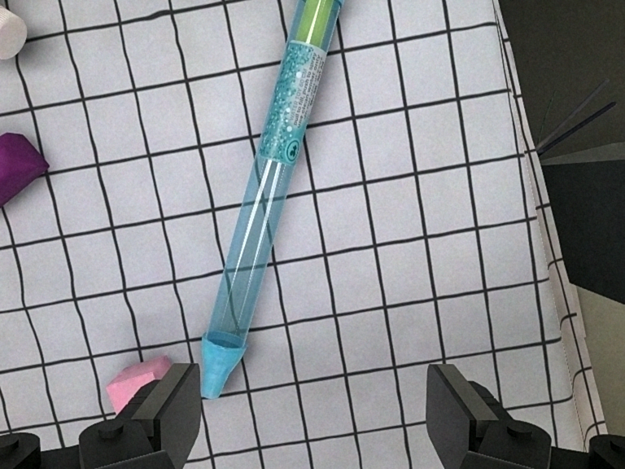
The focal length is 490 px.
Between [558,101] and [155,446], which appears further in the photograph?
[558,101]

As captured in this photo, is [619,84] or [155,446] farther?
[619,84]

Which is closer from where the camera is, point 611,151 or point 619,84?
point 611,151

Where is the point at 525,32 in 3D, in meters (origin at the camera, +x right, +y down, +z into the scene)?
(0.363, -0.345, 0.830)

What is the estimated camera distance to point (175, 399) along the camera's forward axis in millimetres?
119

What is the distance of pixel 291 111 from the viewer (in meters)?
0.323

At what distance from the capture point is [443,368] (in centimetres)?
13.8

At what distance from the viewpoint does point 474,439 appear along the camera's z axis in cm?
10.8

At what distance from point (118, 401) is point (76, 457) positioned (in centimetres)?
26.7

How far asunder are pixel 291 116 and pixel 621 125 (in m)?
0.767

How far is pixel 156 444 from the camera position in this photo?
10.8cm

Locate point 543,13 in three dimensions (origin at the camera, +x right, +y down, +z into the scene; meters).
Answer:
(0.392, -0.375, 0.827)

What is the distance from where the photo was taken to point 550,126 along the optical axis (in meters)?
0.847

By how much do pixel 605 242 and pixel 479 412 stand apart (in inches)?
17.33

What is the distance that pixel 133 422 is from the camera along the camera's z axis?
4.09 inches

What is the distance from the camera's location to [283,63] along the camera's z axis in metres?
0.324

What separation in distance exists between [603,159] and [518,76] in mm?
442
